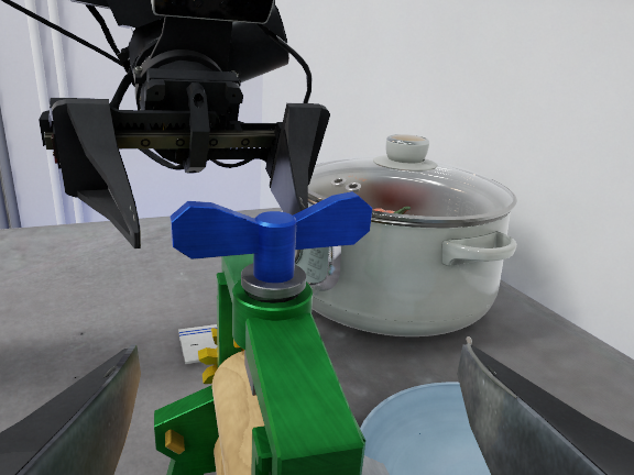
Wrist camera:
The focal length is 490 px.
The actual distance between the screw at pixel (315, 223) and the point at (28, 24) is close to 133.9 cm.
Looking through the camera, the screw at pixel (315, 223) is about 17.4 cm away.
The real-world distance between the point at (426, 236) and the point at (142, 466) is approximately 30.0 cm.
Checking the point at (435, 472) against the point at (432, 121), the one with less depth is the point at (435, 472).
